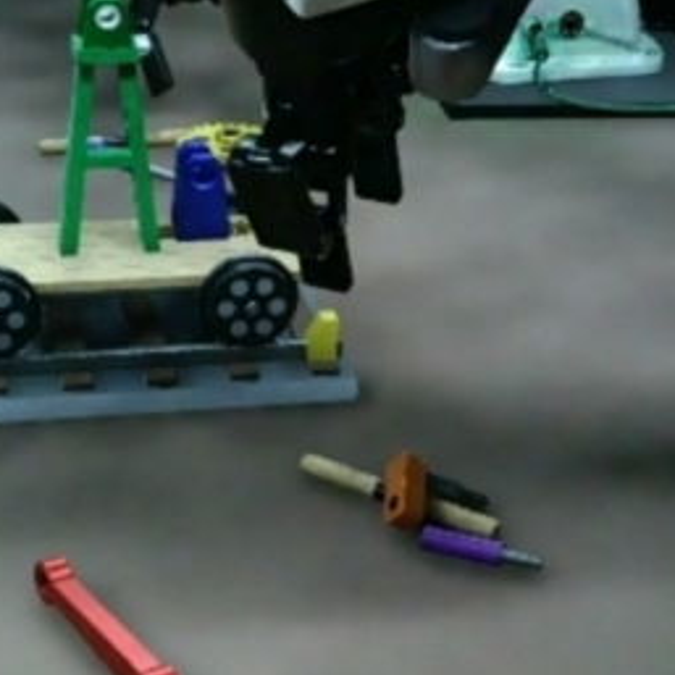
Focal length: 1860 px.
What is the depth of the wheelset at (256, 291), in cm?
99.6
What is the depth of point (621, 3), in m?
1.506
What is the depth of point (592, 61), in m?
1.509
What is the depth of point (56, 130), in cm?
135.7
